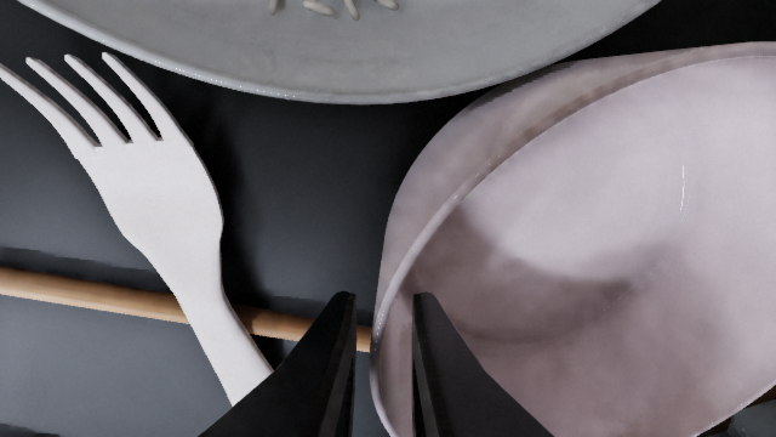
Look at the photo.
The left/right gap between the gripper fingers and the surface at x=55, y=160 measures 0.07 m to the left.
In this image, the white fork sits on the gripper's left.
The left/right displacement of the wooden chopstick @ x=108, y=296 relative to the tool tip is 0.07 m to the left.
From the hand's current position, the surface at x=561, y=33 is to the right.
The white fork sits 0.10 m from the camera.
